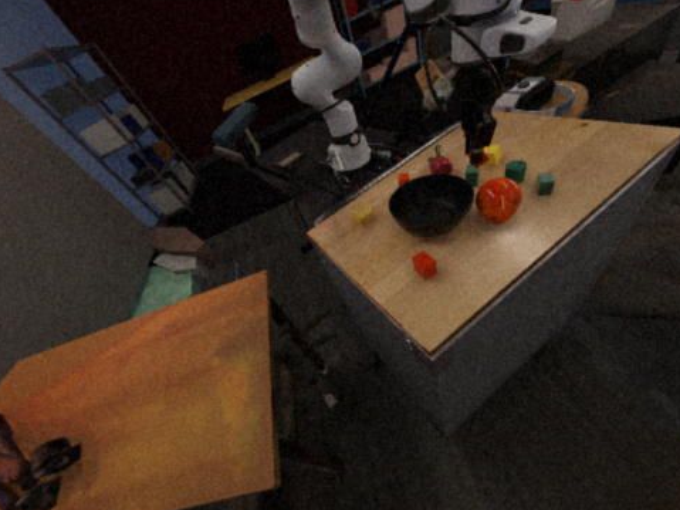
Measured point to point, the fruit at pixel <497, 198> and the black bowl at pixel <435, 209> are 5.5 inches apart.
The camera's distance to the fruit at pixel <497, 198> comes out to 19.5 inches.
The black bowl at pixel <435, 209> is at a depth of 24.2 inches.
The distance from point <477, 182> to the orange-red block at pixel <429, 270> is 11.3 inches.
The camera's distance to the orange-red block at pixel <429, 270> comes out to 19.0 inches.
The distance from the camera to the radish at pixel <447, 166> is 25.8 inches.
Relative to the camera, point <449, 17> sits at a depth of 13.5 inches.
